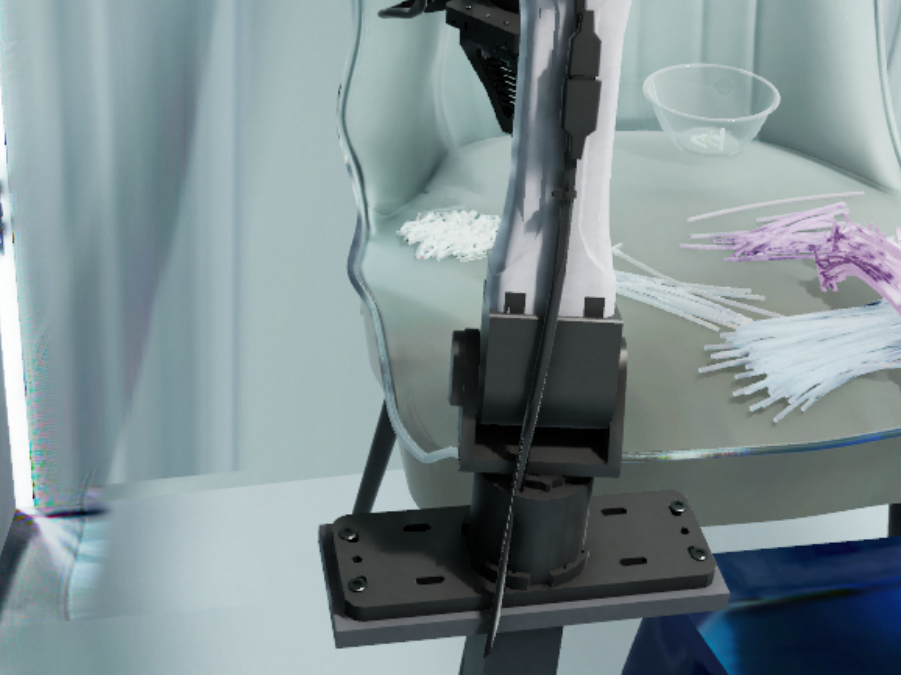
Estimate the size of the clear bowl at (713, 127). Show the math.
True size ≈ 9.2 cm
Edge pixels: (655, 110), (773, 110)
Size in the image = 773 - 655 = 118 px
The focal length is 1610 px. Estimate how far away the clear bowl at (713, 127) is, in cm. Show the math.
Depth = focal length · true size / size in the image = 1610 · 9.2 / 118 = 125.5 cm
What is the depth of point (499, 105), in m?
1.111
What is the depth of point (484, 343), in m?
0.819
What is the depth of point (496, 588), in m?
0.821
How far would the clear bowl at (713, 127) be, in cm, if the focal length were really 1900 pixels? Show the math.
Depth = focal length · true size / size in the image = 1900 · 9.2 / 118 = 148.1 cm
